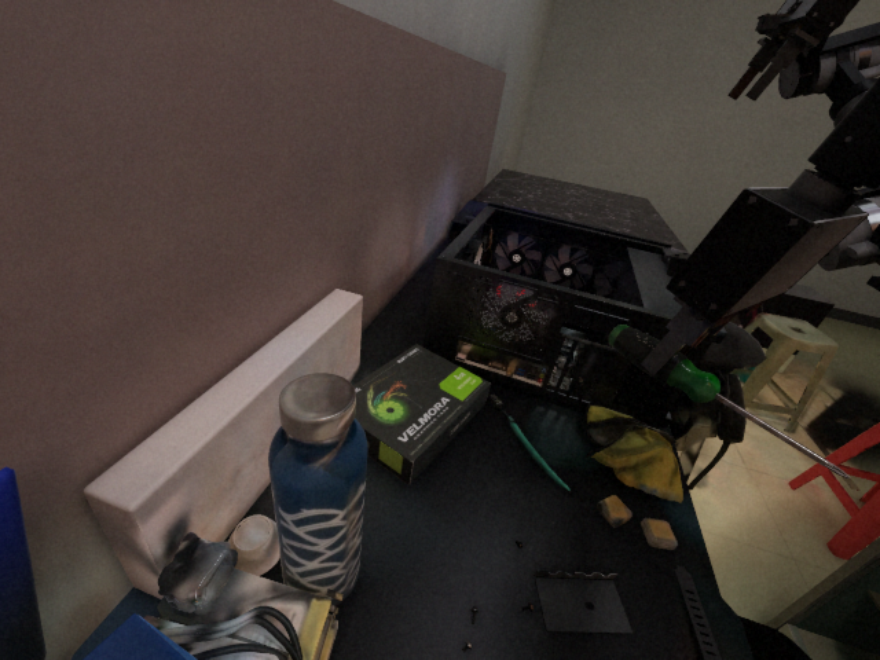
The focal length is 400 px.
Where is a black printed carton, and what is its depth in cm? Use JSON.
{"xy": [403, 422], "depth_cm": 54.3}
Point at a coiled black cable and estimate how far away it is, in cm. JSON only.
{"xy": [226, 627], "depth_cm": 31.0}
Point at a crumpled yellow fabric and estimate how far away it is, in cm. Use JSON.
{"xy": [619, 432], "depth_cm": 62.1}
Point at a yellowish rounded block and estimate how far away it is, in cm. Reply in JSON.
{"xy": [609, 508], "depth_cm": 51.4}
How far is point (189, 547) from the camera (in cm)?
32.0
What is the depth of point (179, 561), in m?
0.313
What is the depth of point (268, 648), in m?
0.311
